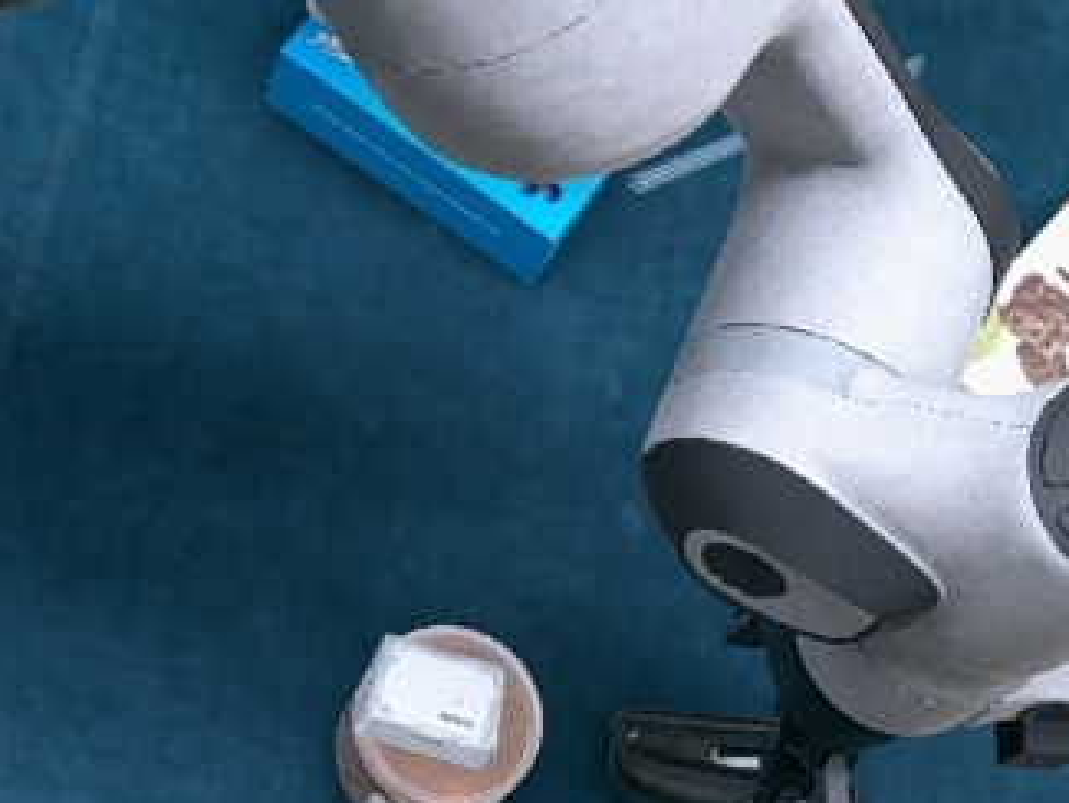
Can I get the width of the small white box seen at (422, 699)? Give it in millimetres.
That'd be about 61mm.
Looking at this photo, what's the depth of the small white box seen at (422, 699)? Give it in millimetres.
The small white box seen at (422, 699) sits about 1075mm away.
